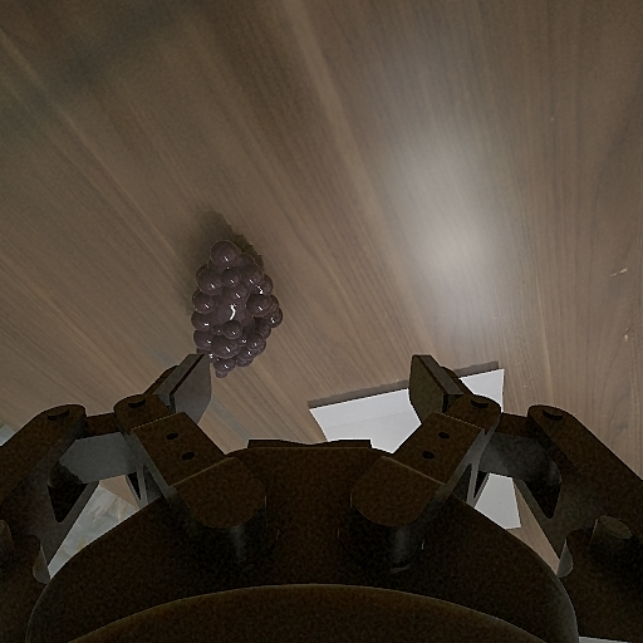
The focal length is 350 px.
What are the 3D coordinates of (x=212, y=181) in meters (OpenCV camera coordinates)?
(-0.084, -0.108, 0.268)

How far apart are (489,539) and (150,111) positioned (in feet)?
0.976

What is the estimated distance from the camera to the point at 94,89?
23.5cm

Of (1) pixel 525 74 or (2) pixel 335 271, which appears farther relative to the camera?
(2) pixel 335 271

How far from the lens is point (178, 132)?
0.249 meters

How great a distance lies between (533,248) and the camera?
297mm

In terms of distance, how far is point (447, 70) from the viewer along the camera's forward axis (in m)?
0.226

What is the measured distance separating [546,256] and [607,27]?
6.06 inches

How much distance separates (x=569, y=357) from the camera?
0.368m

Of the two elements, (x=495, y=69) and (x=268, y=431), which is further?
(x=268, y=431)

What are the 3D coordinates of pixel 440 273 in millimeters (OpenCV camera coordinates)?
(106, -43, 312)

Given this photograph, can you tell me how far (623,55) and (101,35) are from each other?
33.0 centimetres

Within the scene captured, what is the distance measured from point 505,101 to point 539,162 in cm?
5.3

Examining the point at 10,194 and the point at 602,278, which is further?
the point at 602,278

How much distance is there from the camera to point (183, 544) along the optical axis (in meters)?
0.059

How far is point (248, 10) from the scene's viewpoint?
210mm

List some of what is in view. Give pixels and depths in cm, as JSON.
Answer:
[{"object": "dark purple grapes", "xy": [220, 330], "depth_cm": 28.4}]

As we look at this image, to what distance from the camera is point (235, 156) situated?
0.258 metres
